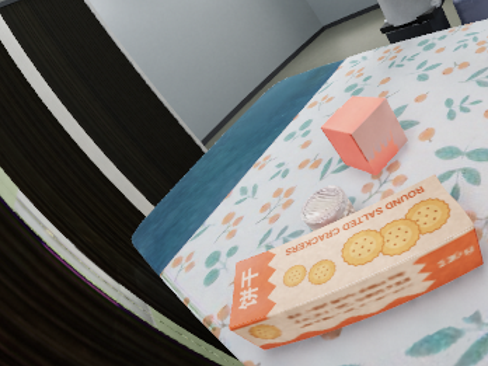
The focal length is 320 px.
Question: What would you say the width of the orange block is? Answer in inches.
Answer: ~3.9 inches

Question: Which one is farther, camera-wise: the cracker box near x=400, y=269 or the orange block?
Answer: the orange block

